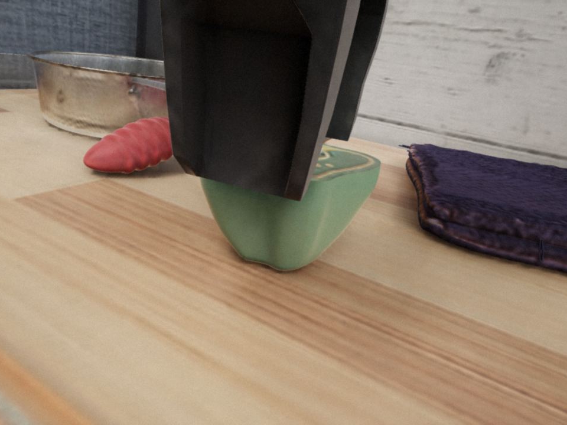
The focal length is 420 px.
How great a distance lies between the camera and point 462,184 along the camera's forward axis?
14.8 centimetres

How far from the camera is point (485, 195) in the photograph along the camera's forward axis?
0.139 metres

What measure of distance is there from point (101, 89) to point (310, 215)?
0.122 m

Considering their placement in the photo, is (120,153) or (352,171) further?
(120,153)

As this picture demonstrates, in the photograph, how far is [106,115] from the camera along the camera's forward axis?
0.168 m

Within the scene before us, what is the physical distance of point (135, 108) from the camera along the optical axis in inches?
6.64

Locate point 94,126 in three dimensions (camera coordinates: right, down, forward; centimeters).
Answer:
(-7.9, -3.6, 17.0)

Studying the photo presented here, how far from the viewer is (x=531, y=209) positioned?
12.8 cm

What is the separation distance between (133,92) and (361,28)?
0.095 meters

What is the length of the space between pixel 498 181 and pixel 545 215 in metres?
0.037

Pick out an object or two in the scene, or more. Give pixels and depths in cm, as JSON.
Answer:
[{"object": "dark purple cloth", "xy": [506, 199], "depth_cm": 13.8}]

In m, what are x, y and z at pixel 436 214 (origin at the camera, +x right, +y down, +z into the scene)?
(0.043, 0.001, 0.121)

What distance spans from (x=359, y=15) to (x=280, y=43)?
64mm

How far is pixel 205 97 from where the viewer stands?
6.7 centimetres

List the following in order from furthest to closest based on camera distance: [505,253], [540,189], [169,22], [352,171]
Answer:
[540,189]
[505,253]
[352,171]
[169,22]

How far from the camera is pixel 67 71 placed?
162mm

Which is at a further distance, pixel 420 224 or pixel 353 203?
pixel 420 224

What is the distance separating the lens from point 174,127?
64 mm
